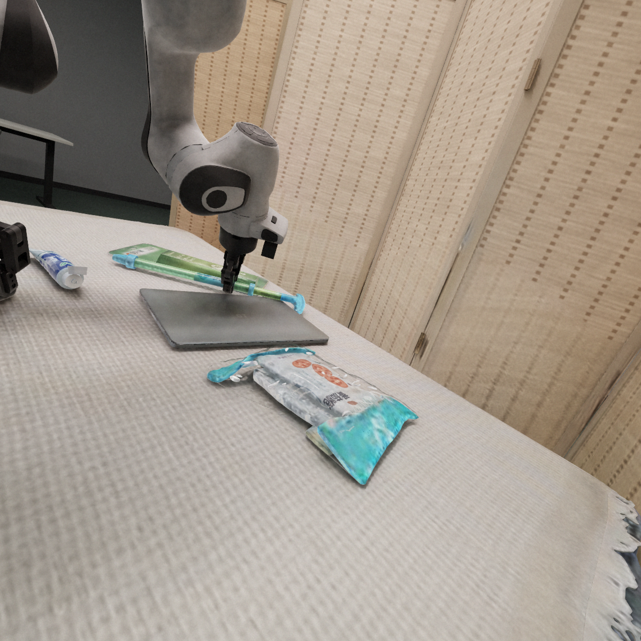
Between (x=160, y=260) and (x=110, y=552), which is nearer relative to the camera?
(x=110, y=552)

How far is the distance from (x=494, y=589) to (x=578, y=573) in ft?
0.38

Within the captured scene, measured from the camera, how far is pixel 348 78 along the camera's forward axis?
3.864 ft

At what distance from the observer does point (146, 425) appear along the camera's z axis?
0.36m

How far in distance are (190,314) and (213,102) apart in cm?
142.8

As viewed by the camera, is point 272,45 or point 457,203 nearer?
point 457,203

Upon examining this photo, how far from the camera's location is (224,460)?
0.34 meters

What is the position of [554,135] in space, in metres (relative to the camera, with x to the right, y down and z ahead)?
(0.491, -0.389, 0.717)

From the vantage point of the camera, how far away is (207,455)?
34.4 cm

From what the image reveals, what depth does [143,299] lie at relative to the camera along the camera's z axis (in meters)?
0.61

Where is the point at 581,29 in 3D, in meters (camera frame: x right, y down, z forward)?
(0.512, -0.571, 0.667)

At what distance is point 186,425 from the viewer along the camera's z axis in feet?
1.23

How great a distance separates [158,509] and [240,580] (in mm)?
85

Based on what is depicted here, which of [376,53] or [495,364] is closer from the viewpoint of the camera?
[495,364]

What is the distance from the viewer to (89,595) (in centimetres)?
21.6

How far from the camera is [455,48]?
1.07 metres

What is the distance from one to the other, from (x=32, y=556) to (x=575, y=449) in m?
1.02
